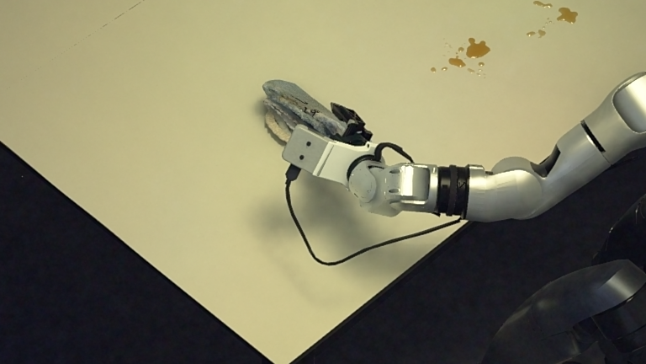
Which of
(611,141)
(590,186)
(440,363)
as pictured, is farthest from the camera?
(590,186)

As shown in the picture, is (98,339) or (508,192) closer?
(508,192)

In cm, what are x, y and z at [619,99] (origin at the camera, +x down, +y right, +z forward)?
(-10.1, 36.4, 309.8)

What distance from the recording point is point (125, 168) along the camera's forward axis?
3.37m

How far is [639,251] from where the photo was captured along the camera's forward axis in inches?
144.79

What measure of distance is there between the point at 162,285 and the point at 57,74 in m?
0.82

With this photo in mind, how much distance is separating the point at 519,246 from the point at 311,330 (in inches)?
45.93

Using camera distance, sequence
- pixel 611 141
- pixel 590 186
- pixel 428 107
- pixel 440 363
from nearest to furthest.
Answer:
pixel 611 141, pixel 428 107, pixel 440 363, pixel 590 186

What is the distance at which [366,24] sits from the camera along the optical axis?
3560 millimetres

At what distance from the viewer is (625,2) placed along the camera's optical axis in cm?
360.5

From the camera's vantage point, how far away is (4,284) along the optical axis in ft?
13.83

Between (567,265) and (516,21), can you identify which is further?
(567,265)

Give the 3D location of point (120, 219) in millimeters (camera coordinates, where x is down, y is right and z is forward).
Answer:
(49, -265, 3307)

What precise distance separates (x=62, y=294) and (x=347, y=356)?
490 millimetres

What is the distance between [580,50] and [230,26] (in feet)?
1.62

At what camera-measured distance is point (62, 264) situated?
4.25 m

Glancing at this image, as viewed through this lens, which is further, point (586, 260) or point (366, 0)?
point (586, 260)

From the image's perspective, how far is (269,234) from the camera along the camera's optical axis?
3.30 metres

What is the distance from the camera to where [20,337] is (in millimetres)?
4142

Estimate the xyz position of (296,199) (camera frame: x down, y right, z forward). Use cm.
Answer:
(2.3, -3.5, 333.9)

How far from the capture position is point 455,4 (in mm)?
3591

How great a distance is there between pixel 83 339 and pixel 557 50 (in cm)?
104.2

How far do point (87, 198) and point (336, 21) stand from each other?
474 mm
